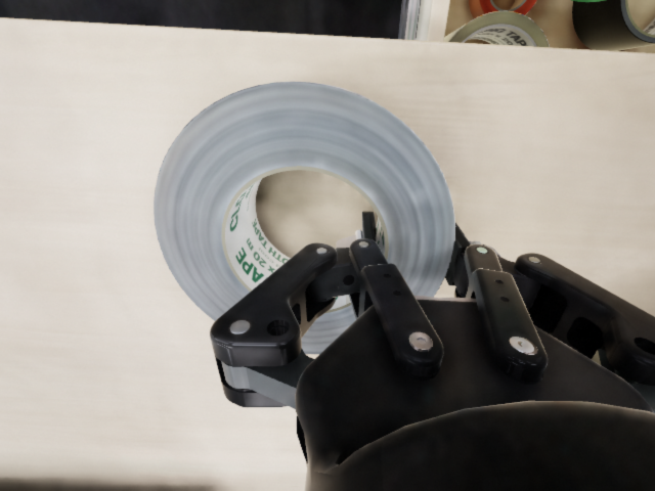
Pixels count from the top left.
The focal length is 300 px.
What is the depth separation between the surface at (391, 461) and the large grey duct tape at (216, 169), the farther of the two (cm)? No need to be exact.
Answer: 9
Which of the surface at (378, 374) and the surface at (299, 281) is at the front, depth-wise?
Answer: surface at (378, 374)
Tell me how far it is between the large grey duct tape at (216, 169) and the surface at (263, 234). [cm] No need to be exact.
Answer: 7
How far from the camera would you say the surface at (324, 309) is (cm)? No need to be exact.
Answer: 12
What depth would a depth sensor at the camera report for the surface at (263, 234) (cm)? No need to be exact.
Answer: 19
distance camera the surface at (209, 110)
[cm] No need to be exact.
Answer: 11
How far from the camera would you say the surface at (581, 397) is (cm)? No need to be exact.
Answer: 6
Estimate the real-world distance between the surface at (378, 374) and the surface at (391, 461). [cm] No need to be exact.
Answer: 3
